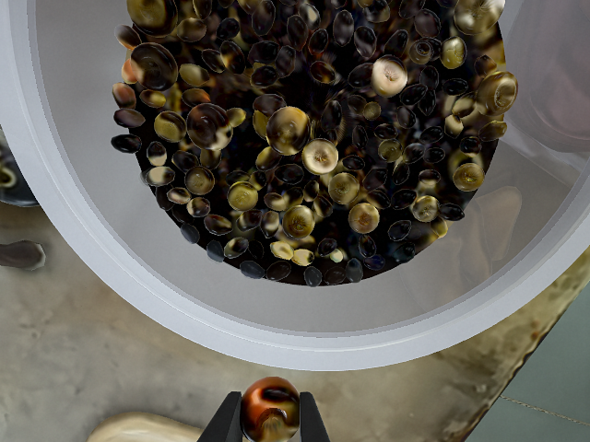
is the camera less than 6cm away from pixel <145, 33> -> No
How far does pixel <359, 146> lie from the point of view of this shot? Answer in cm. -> 13.3cm
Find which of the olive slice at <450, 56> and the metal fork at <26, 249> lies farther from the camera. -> The metal fork
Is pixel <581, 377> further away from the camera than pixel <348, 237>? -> Yes
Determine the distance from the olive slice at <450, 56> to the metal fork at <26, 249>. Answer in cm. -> 25.2cm
